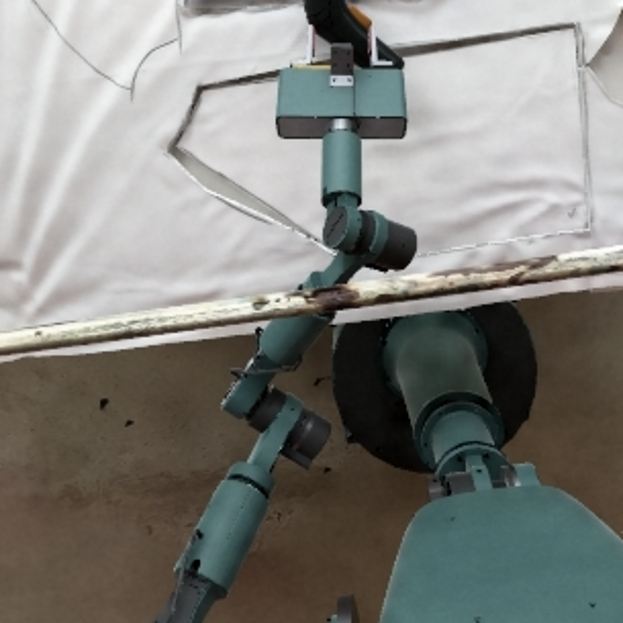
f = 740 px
Please report the distance between the lens and the point at (56, 352). I need it in centimetres. Number only. -> 115.0
Tell me if the rusty white bar at (407, 293) is beyond 40 centimeters from the camera. (yes/no) -> Yes
quick check: the point at (174, 276) or the point at (464, 409) closer to cam? -> point at (174, 276)
If you measured straight from the point at (56, 352) to the rusty white bar at (407, 293) with a ruler, what would you get? I need it in centimetres. Number only. -> 63.0
Relative to the camera, is the point at (368, 336) nearer than the point at (237, 240)? (yes/no) -> No
Work out how far the point at (23, 258) is from the camera's viewpoint. I need it in centimetres. Number only. -> 111.2
What is the true 3D distance from the point at (368, 336) to the point at (174, 276)? I need it in centimetres. Number only. -> 68.9
Can you tell how far the point at (505, 103) is from the camera? I need it in centimetres. Number only. -> 101.6
